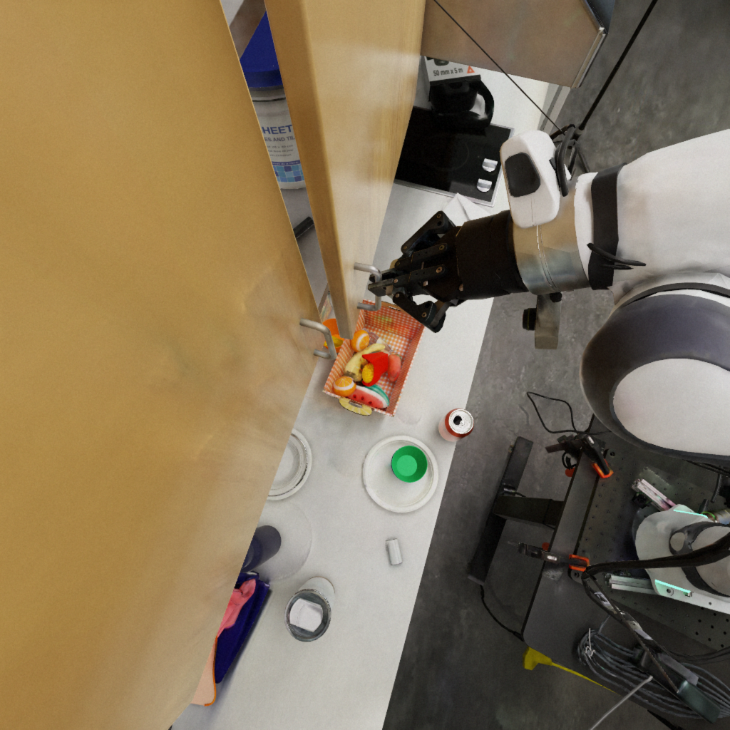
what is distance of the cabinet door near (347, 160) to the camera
31.2 cm

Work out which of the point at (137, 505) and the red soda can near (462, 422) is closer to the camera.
The point at (137, 505)

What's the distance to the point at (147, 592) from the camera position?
27.2 cm

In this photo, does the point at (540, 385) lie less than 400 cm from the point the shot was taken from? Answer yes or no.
Yes

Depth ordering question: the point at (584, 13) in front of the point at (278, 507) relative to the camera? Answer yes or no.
Yes

